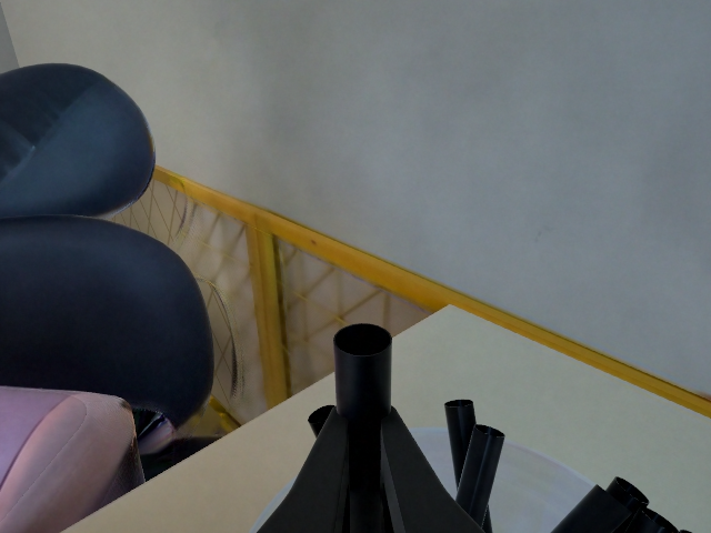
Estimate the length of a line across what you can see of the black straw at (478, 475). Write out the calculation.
True span: about 1.1 cm
Edges: (462, 471), (494, 479)
Span in pixels = sqrt((494 - 462)^2 + (479 - 471)^2) = 33 px
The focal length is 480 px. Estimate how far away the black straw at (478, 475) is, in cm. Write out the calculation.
Distance from the camera = focal length * true span / span in pixels = 480 * 1.1 / 33 = 16.0 cm
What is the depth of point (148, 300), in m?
0.658
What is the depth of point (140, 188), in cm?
70.0
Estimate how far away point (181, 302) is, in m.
0.704
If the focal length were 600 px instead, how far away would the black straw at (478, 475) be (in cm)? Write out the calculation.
Distance from the camera = focal length * true span / span in pixels = 600 * 1.1 / 33 = 20.0 cm
